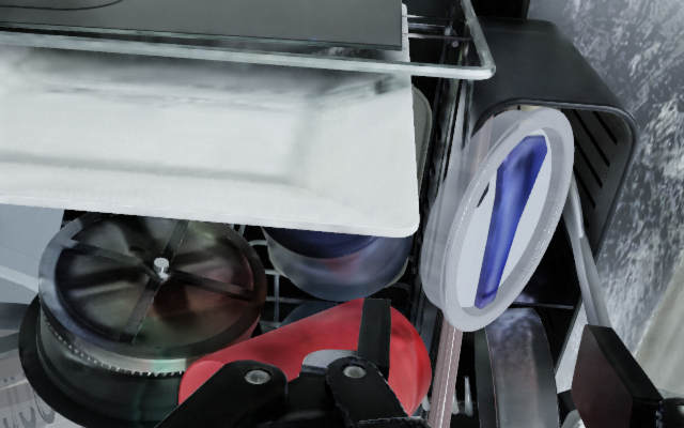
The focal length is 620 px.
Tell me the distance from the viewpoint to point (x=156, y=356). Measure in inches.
Approx. 8.9 in

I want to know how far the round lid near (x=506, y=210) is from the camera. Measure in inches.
Approx. 9.0 in

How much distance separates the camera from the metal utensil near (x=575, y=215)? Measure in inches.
Approx. 10.4 in

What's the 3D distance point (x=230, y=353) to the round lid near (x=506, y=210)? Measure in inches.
Approx. 4.5 in

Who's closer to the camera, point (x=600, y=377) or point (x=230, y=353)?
Point (x=600, y=377)

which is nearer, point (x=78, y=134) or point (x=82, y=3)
Point (x=78, y=134)

